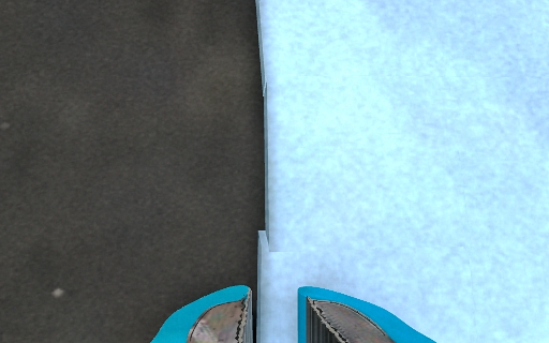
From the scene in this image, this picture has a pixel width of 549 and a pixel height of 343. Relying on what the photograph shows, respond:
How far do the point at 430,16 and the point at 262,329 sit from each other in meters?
0.144

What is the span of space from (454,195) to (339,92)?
0.059 meters

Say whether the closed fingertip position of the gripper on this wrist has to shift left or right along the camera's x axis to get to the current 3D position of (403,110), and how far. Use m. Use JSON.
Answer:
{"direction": "right", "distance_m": 0.050}

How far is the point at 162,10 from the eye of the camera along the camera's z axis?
215 mm

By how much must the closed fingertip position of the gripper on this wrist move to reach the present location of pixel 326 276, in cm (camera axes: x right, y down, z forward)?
(1.8, -1.3, 1.0)

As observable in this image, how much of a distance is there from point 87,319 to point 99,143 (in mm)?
65

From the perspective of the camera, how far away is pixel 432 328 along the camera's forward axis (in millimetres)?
177

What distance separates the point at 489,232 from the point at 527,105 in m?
0.056

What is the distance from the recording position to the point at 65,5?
213 millimetres

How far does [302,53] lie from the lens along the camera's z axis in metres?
0.207

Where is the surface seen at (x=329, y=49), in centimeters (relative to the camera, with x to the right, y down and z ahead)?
(2.2, -4.9, 20.8)

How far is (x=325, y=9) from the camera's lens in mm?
213

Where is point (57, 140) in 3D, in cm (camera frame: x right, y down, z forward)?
(-8.3, -1.2, 19.5)

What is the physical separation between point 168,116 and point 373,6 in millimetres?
97

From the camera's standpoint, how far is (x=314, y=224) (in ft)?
0.609

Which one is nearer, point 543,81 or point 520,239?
point 520,239

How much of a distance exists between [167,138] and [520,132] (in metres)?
0.138

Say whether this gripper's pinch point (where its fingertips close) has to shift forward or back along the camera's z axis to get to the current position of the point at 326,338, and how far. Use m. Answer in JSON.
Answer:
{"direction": "back", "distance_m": 0.036}

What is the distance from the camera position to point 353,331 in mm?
132

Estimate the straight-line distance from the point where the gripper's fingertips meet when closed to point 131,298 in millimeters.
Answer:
52

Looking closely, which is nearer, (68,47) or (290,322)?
(290,322)

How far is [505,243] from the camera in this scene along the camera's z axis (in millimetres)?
187

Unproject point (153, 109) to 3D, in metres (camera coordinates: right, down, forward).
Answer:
(-0.047, -0.024, 0.201)

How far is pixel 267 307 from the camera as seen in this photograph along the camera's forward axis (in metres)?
0.176
